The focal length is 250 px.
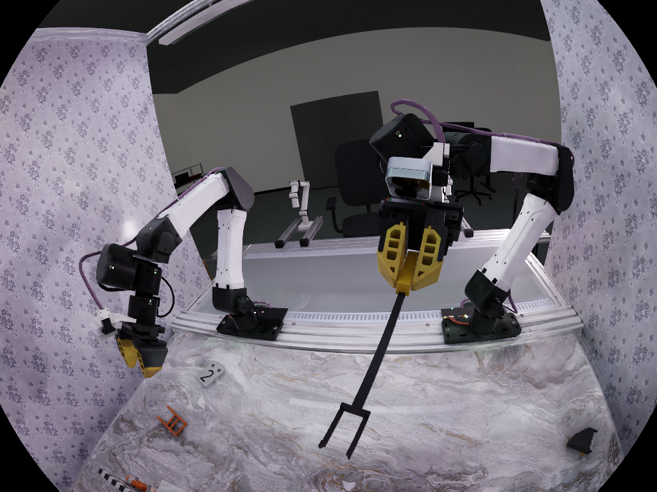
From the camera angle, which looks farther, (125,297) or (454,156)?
(125,297)

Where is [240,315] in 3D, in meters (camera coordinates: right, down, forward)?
(-0.229, 0.181, 0.608)

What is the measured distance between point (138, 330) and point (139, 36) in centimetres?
91.6

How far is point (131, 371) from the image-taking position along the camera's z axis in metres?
0.518

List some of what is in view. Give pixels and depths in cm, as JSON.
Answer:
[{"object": "card", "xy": [204, 379], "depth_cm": 49.7}, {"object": "fork", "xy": [373, 369], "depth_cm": 16.1}]

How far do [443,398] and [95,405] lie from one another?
0.855 metres

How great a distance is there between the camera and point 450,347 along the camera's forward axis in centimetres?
48.4

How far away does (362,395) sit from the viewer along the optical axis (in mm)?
142

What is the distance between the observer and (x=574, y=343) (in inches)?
13.98

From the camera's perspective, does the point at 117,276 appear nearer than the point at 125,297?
Yes

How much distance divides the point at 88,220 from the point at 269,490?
0.739 metres

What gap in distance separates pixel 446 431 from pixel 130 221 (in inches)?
36.78

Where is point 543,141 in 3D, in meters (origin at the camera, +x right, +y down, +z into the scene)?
(0.393, -0.192, 0.311)

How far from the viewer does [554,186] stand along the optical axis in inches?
12.69

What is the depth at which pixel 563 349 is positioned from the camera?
0.360 m

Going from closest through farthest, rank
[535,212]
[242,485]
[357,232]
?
[242,485] < [535,212] < [357,232]

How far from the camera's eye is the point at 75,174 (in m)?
0.395

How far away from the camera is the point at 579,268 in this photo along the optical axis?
42.2 centimetres
